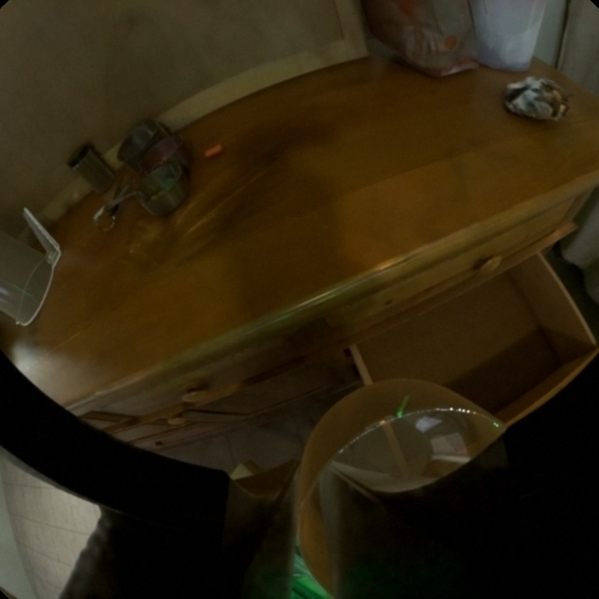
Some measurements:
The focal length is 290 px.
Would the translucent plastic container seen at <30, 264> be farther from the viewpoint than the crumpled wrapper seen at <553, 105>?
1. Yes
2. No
1
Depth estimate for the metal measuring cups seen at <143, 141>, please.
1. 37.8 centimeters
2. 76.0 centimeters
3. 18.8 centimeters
1
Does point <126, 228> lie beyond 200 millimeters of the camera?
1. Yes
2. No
1
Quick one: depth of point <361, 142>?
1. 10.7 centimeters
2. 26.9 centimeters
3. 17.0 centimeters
2
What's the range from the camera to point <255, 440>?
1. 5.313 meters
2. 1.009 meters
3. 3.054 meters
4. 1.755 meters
2
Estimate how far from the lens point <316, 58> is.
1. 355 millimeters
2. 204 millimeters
1
